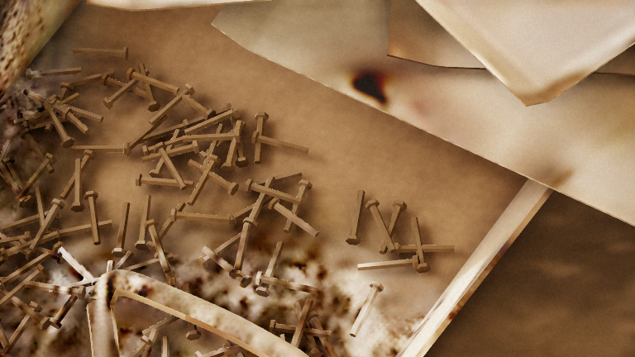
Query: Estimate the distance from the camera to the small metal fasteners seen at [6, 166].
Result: The small metal fasteners seen at [6, 166] lie at roughly 42cm from the camera.
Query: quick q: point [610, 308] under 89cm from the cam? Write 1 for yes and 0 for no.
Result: 1
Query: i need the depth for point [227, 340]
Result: The z-distance from the camera to point [227, 340] is 39cm.
